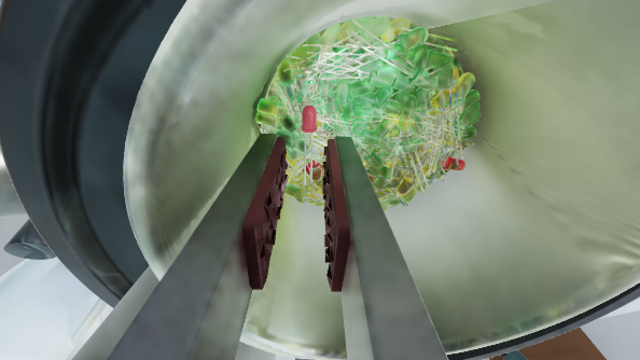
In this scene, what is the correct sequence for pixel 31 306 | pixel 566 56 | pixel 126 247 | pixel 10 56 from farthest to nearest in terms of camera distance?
pixel 31 306, pixel 126 247, pixel 10 56, pixel 566 56

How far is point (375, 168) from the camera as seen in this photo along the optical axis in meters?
0.098

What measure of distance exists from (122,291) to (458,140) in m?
0.281

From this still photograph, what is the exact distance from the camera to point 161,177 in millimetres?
38

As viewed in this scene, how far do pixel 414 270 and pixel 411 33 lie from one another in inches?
3.37

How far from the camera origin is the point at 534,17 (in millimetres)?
45

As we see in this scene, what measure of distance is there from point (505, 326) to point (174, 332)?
88mm

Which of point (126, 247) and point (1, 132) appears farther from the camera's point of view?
point (126, 247)

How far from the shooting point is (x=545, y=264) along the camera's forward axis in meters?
0.066

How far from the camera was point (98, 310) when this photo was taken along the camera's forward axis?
0.347 metres

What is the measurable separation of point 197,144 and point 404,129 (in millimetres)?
70

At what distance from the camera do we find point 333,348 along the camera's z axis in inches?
3.11

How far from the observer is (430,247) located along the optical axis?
3.85 inches

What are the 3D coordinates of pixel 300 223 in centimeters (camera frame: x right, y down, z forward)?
(-1.0, 2.1, 11.2)

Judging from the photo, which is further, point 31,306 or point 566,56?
point 31,306

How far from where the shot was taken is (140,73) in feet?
0.352

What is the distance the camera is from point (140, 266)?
19.7cm

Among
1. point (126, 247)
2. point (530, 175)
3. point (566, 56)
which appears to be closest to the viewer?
point (566, 56)

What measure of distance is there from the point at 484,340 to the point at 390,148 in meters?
0.068

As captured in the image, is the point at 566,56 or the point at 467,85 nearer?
the point at 566,56

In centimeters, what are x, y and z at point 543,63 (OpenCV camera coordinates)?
(5.1, -2.7, 5.3)

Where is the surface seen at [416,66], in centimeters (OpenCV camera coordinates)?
(3.1, -3.7, 7.5)

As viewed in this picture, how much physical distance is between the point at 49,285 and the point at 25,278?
0.081 ft
